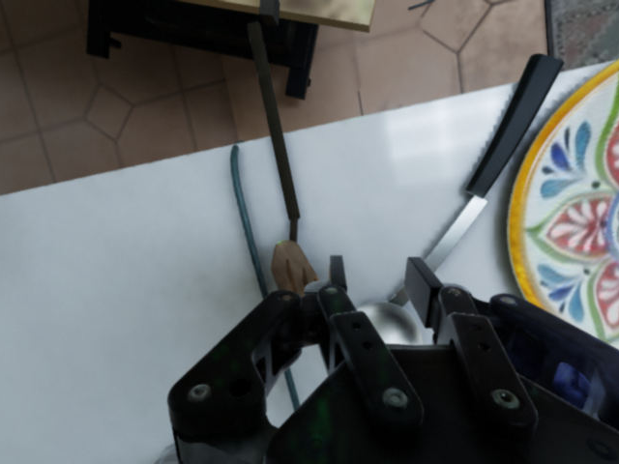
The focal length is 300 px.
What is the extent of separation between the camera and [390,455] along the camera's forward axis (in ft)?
0.199

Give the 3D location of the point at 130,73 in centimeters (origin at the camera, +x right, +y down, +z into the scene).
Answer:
(-77.1, -68.2, 131.2)

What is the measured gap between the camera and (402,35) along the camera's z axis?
3.542 feet

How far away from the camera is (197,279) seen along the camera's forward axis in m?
0.305

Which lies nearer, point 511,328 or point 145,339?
point 511,328

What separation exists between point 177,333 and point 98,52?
4.378 ft

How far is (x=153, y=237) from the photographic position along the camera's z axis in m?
0.306

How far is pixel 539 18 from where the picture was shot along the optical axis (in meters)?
0.993

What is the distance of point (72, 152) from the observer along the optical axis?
4.672ft

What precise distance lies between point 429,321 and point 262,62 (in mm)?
240

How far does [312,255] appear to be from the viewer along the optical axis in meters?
0.279

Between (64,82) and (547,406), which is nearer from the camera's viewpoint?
(547,406)

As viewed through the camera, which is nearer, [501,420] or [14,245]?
[501,420]

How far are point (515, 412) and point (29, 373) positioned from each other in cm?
49.8

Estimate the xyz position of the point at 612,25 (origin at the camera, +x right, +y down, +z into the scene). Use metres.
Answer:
(1.026, -0.697, 0.953)

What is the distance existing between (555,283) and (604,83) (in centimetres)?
15.1

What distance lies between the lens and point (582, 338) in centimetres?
9.0
